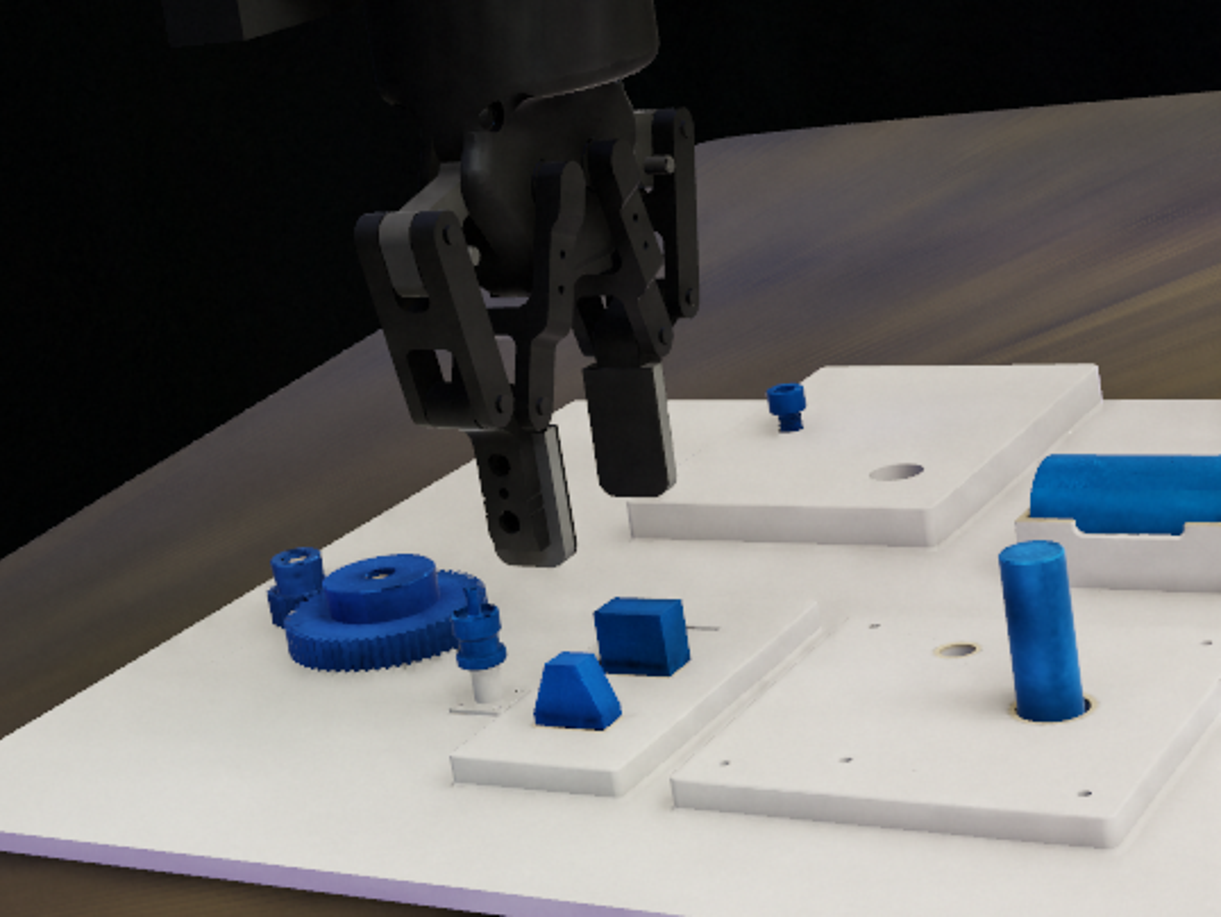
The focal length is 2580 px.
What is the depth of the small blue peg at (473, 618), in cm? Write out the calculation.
Actual span ~ 2.3 cm
Endpoints: (467, 585), (484, 669)
Apparent span = sqrt((484 - 467)**2 + (669 - 585)**2) = 86 px
Distance from the camera = focal length * actual span / apparent span = 2580 * 2.3 / 86 = 69.0 cm
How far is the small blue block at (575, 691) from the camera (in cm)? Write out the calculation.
Actual span ~ 2.0 cm
Endpoints: (538, 691), (615, 691)
Apparent span = 615 - 538 = 77 px
Distance from the camera = focal length * actual span / apparent span = 2580 * 2.0 / 77 = 67.0 cm
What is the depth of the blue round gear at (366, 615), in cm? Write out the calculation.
Actual span ~ 6.0 cm
Endpoints: (286, 632), (485, 592)
Apparent span = sqrt((485 - 286)**2 + (632 - 592)**2) = 203 px
Distance from the camera = focal length * actual span / apparent span = 2580 * 6.0 / 203 = 76.3 cm
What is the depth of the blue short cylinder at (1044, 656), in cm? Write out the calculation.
Actual span ~ 4.3 cm
Endpoints: (1030, 540), (1052, 721)
Apparent span = sqrt((1052 - 1030)**2 + (721 - 540)**2) = 182 px
Distance from the camera = focal length * actual span / apparent span = 2580 * 4.3 / 182 = 61.0 cm
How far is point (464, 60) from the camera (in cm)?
64.1
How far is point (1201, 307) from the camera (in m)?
1.02
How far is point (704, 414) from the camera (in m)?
0.96
